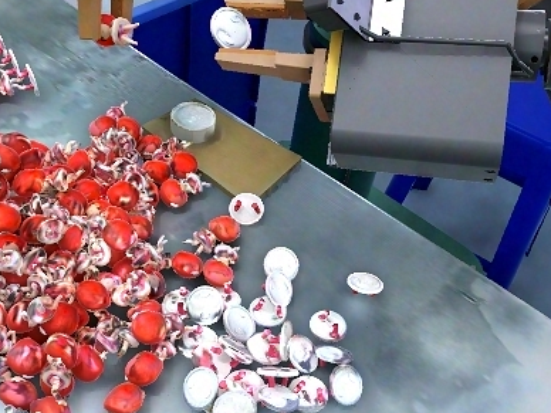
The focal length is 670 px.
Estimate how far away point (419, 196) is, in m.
1.692
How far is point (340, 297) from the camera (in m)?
0.468
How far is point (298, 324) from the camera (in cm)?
44.7
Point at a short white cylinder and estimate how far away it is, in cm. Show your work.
Position in the image: (198, 122)
Edge pixels: (170, 122), (215, 122)
Span in the image = 215 − 170 = 45 px
Actual span ≈ 3.5 cm
Distance from the camera = focal length × actual span ÷ span in the image = 670 × 3.5 ÷ 45 = 52.1 cm
